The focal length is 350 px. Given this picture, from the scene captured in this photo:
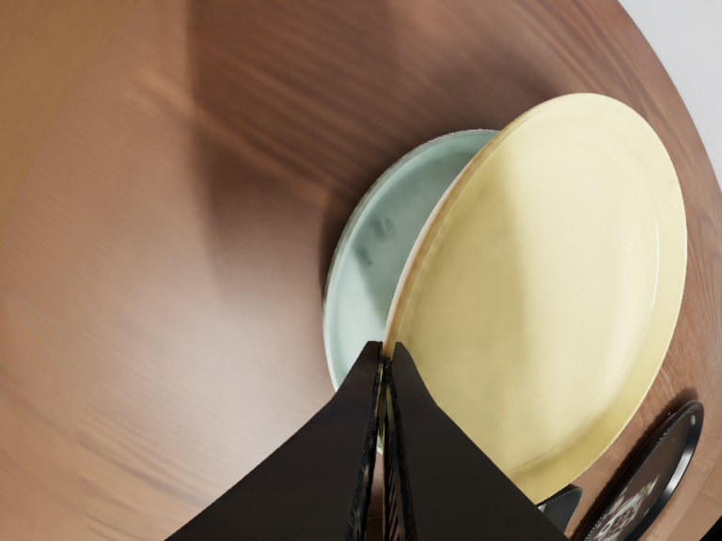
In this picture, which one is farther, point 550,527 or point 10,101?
point 10,101

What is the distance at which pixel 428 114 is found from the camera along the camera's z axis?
0.554 feet

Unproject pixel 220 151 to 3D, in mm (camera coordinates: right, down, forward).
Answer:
(-65, -55, 145)

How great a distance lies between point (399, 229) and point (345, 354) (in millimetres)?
64

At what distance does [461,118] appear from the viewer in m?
0.174

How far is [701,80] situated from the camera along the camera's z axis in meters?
0.203

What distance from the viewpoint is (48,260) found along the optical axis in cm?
12.6

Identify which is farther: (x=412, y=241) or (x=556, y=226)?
(x=412, y=241)

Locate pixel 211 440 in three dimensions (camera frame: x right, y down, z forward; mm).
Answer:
(-82, 92, 161)

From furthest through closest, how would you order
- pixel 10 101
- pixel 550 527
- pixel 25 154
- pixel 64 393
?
pixel 64 393
pixel 25 154
pixel 10 101
pixel 550 527

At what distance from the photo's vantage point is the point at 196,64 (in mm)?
135

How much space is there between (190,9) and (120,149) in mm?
82

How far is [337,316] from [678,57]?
0.432m

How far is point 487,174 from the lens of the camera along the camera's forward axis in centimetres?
10.0

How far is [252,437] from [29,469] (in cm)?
17.5

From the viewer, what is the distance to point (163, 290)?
14.6cm

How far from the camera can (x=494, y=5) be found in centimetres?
17.1
